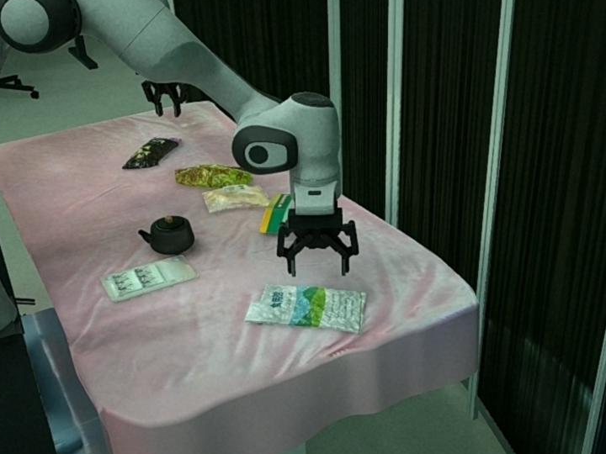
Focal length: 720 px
From the camera's point of view, which is nearer: the point at (13, 39) or the black pot at (172, 239)?
The point at (13, 39)

How far does the point at (280, 230) lie from the point of view of this shot in mm?
1271 mm

What depth does the camera see the point at (354, 301) at in mm?
1349 mm

How far is the point at (295, 155) from me, looking through this camera in mm?
1170 mm

